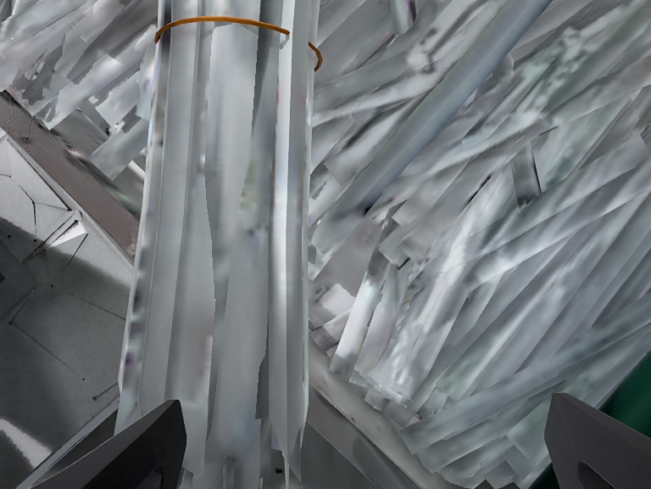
<question>If I'm looking through this camera, how far away is the spot at pixel (x=352, y=87)? [centimeters] A rough figure will do. Return JSON.</question>
<answer>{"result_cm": 35}</answer>
<question>How far away along the pointing direction is the long flat strip near (x=442, y=94) from the gripper fingertips? [centimeters] A rough figure will do. Return JSON.</question>
<answer>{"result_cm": 27}</answer>
<question>In the wrist camera, up or down from the end effector centerline, how far is the long flat strip near (x=442, y=94)? [centimeters] A rough figure will do. Return JSON. Positive means up.</question>
<answer>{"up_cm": 5}</answer>
<question>For alignment with the spot at pixel (x=520, y=137), how should the TCP move sideways and vertically in the tool frame? [centimeters] A rough figure will do. Return JSON. Positive means left and up.</question>
<answer>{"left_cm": -13, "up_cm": 2}</answer>
<question>gripper has to go right for the long flat strip near (x=442, y=94)? Return JSON.</question>
<answer>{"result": true}</answer>
<question>For a straight-on approach to the spot at pixel (x=502, y=140), what lateral and vertical repositioning does the gripper need first? [centimeters] A rough figure will do. Return JSON. Count left and up as positive.</question>
<answer>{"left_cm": -12, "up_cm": 2}</answer>
<question>up/down in my cam frame to face the spot at pixel (x=352, y=87)
Return JSON.</question>
<answer>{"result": "up"}</answer>
